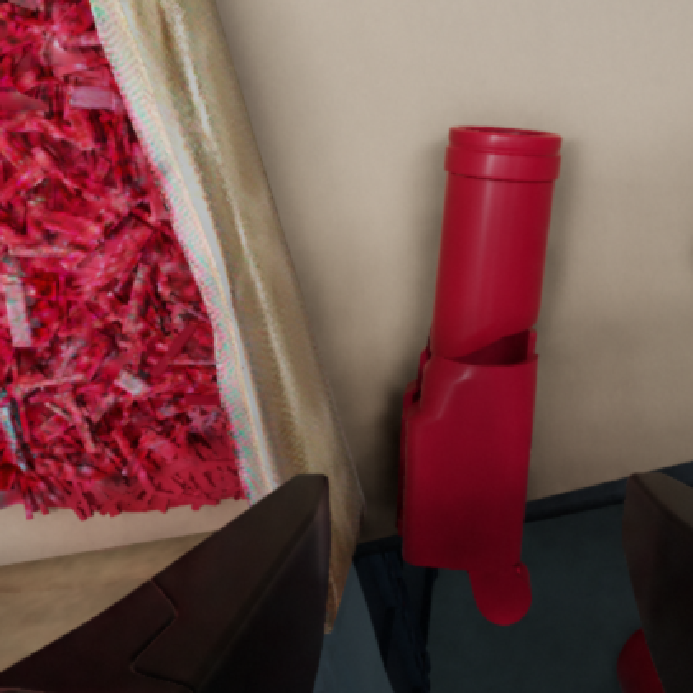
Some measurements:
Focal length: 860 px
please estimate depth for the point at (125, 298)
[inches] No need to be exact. 9
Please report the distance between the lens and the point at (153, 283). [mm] 227
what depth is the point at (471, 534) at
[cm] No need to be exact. 21
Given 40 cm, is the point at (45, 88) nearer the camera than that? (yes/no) yes
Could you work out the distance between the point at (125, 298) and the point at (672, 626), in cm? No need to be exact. 17
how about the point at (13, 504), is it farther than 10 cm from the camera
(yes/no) yes
